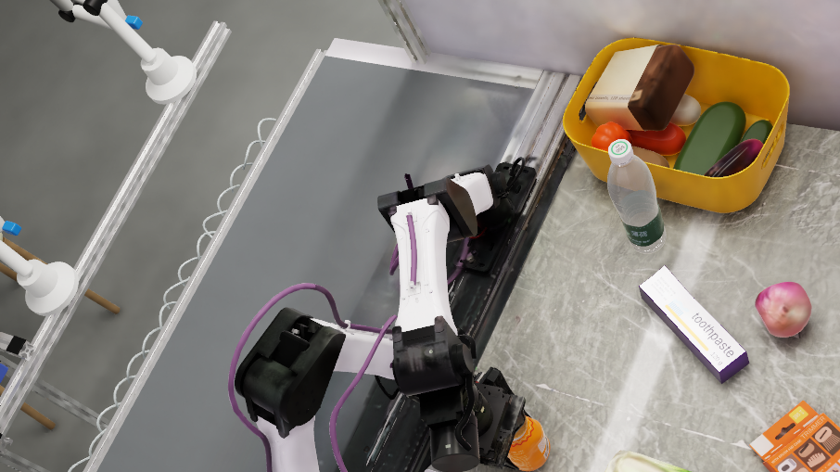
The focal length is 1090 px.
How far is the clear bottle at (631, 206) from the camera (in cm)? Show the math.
Physical size ≈ 5.8 cm
Edges: (617, 210), (656, 199)
Apparent size = sqrt((656 - 617)^2 + (210 - 199)^2) = 41 px
Distance from the camera = focal length * physical size / apparent size = 1090 * 5.8 / 41 = 154.2 cm
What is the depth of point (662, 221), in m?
1.618
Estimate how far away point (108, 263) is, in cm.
310.6
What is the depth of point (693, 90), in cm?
171.6
